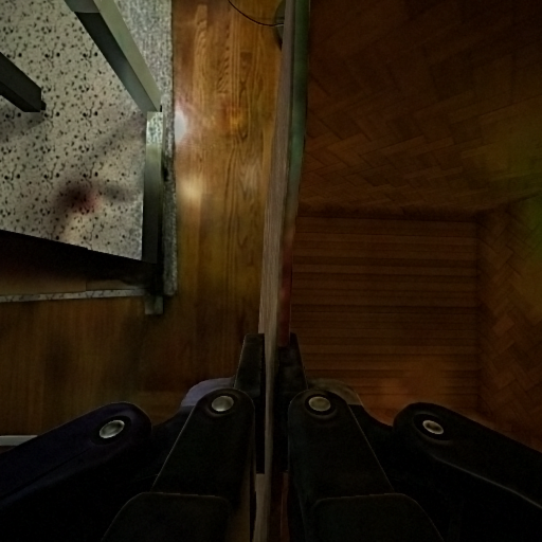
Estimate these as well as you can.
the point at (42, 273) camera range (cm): 51.4
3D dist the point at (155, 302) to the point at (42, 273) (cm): 60.2
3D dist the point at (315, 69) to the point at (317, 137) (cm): 6.6
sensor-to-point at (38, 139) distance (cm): 111.9
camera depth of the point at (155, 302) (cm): 110.1
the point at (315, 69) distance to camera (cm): 14.1
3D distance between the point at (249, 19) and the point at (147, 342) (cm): 149.9
